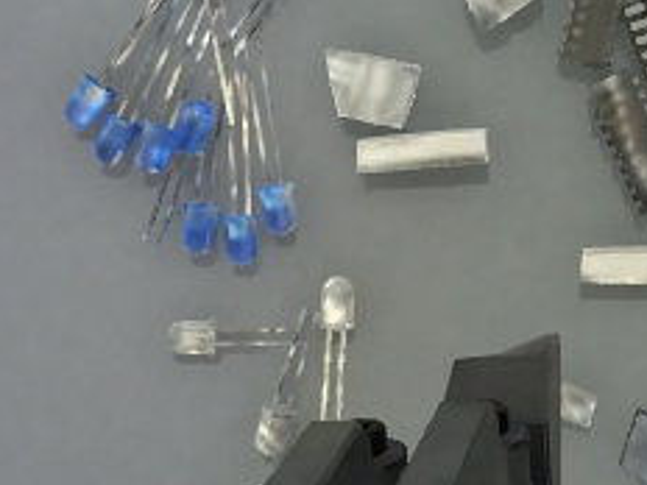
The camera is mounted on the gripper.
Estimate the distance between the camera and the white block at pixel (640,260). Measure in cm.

Roughly 26.4 cm

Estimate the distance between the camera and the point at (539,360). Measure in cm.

Roughly 19.9 cm

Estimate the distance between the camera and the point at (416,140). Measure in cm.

Roughly 26.7 cm

